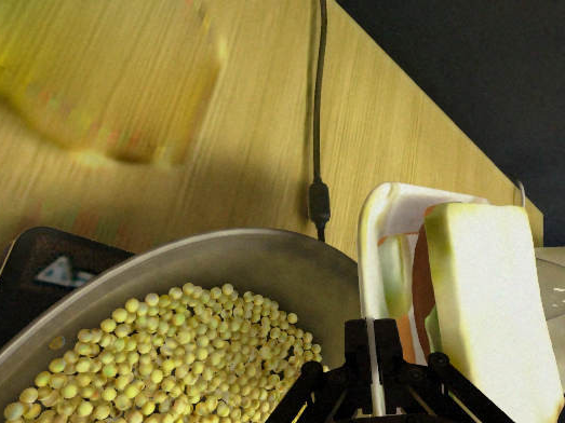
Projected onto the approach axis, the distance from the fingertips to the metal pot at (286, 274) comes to 3 inches.
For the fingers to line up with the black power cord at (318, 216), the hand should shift 1 inch left.
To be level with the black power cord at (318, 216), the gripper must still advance 8 inches.
